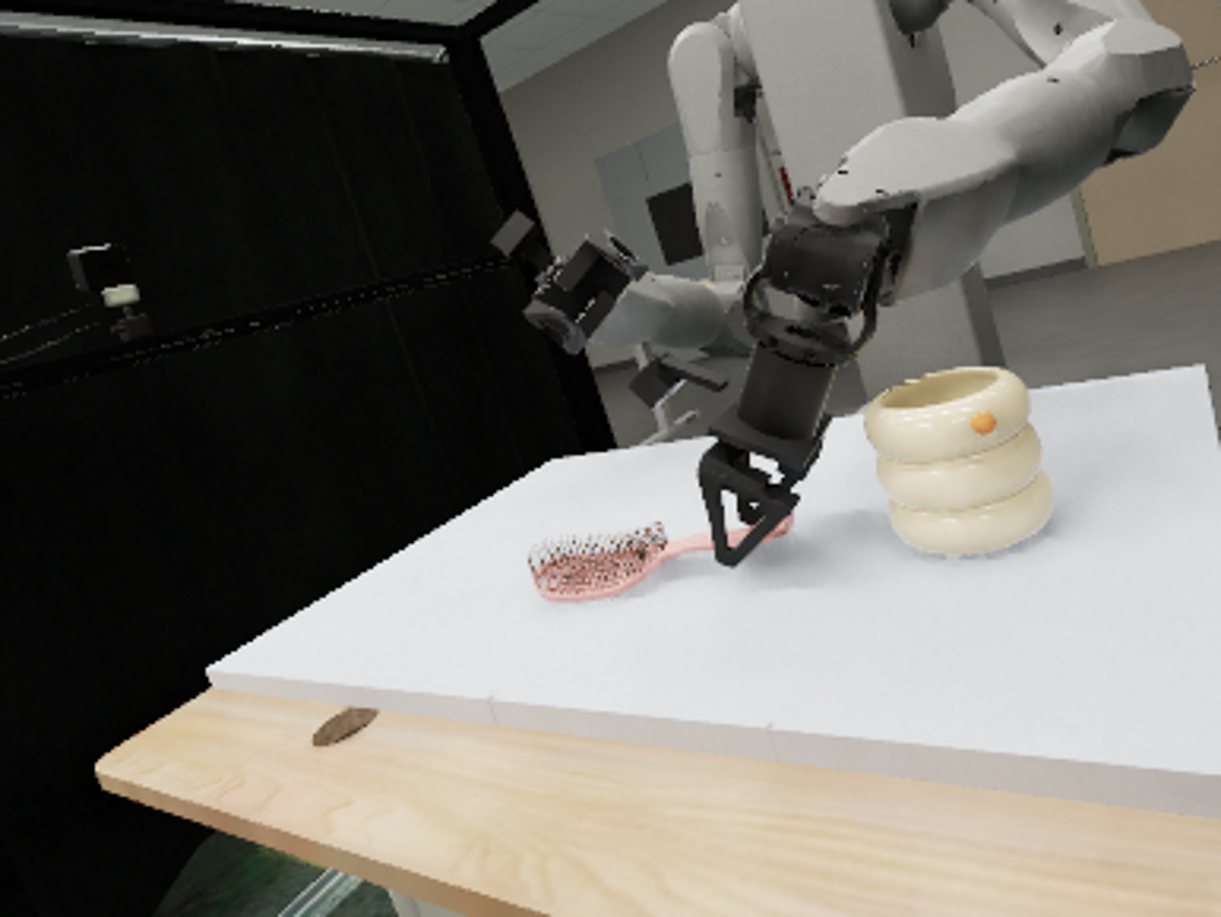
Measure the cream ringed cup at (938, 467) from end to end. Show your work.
Actual span ≈ 10.1 cm
Edge pixels: (879, 482), (1040, 442)
Span in pixels = √((1040 - 879)² + (482 - 442)²) = 166 px
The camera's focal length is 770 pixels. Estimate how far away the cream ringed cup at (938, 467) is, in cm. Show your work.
Distance = focal length × actual span / span in pixels = 770 × 10.1 / 166 = 46.8 cm
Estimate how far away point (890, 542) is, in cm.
52.5
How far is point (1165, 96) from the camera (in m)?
0.667
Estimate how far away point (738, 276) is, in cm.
128.9
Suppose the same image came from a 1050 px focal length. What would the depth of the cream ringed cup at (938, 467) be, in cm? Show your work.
Distance = focal length × actual span / span in pixels = 1050 × 10.1 / 166 = 63.9 cm
